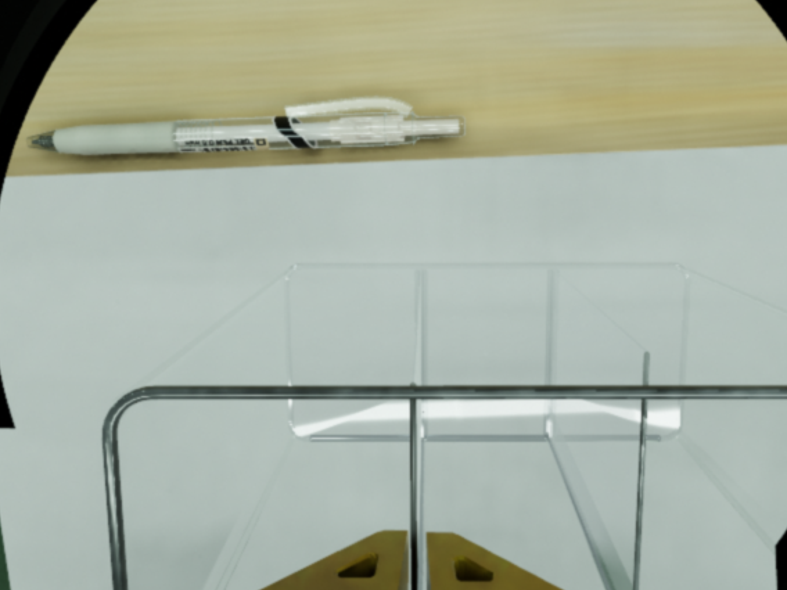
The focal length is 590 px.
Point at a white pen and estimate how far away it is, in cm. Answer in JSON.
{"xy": [129, 140], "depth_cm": 19.4}
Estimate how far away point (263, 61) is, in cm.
20.0
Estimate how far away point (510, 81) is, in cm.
19.8
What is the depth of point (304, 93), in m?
0.201
